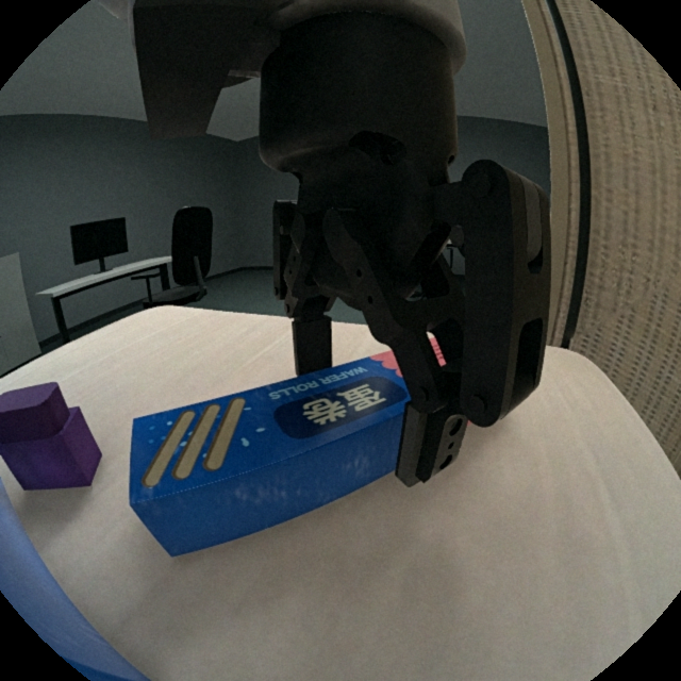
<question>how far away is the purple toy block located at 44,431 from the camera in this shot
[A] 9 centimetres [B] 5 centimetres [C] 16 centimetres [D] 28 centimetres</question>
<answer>A</answer>
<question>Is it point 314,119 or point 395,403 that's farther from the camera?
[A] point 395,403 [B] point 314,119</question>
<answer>A</answer>
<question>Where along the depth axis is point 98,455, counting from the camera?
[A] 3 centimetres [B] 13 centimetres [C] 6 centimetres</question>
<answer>B</answer>
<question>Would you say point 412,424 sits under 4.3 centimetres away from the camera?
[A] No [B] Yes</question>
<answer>A</answer>
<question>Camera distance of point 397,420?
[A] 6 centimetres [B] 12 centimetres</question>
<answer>B</answer>
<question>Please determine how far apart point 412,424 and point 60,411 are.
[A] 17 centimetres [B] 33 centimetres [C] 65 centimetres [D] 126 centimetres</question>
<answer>A</answer>
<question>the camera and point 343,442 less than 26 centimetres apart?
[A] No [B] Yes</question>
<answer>B</answer>
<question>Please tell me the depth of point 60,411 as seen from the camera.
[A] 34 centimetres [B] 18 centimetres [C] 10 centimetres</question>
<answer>C</answer>
